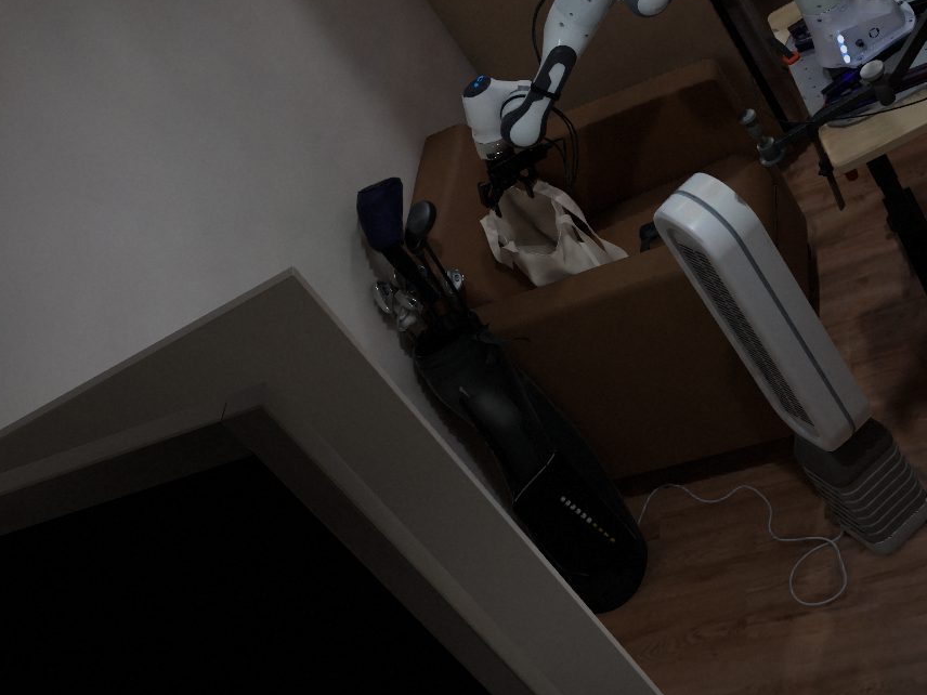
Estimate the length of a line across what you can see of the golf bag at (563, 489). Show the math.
Actual size: about 83.3 cm
Endpoints: (446, 312), (633, 595)
Size in pixels = sqrt((633 - 446)^2 + (595 - 312)^2) = 339 px
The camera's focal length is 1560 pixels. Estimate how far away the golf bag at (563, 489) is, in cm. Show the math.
Depth = focal length * actual size / size in pixels = 1560 * 83.3 / 339 = 383.3 cm
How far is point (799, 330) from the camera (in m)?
3.08
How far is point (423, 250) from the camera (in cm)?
374.1
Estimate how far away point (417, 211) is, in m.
3.54
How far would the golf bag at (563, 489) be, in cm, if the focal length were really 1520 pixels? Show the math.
Depth = focal length * actual size / size in pixels = 1520 * 83.3 / 339 = 373.5 cm
